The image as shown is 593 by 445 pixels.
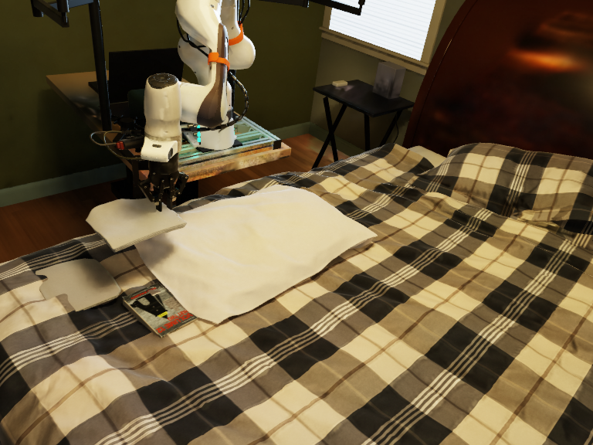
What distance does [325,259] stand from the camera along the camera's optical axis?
140.8 centimetres

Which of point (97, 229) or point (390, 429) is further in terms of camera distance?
point (97, 229)

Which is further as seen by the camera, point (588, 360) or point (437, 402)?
point (588, 360)

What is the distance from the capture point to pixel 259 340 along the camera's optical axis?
1.165m

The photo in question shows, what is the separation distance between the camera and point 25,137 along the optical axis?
2475mm

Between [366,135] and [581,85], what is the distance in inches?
45.44

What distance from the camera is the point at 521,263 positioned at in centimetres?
155.1

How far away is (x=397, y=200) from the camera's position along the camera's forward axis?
1.834 m

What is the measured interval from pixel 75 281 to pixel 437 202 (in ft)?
4.256

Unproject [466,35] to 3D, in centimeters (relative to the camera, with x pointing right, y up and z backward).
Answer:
(85.3, 93.8, -236.2)

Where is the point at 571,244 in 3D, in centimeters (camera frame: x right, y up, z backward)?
(95.9, -7.7, -164.3)

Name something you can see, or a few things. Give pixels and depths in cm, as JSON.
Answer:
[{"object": "folding side table", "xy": [362, 97], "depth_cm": 291.2}, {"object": "folded sheet", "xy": [132, 222], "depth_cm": 120.7}, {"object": "white pillow", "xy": [266, 249], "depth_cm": 134.3}, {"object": "grey paperback book", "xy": [147, 309], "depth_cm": 117.3}, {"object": "plaid pillow", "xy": [560, 196], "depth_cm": 171.7}]

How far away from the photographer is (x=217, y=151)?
1.730 m

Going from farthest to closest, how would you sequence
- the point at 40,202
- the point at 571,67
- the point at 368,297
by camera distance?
the point at 40,202, the point at 571,67, the point at 368,297

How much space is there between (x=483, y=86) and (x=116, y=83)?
5.590 ft

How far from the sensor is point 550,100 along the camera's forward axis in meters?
2.102

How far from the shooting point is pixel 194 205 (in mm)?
1634

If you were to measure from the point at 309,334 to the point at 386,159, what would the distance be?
1.147 m
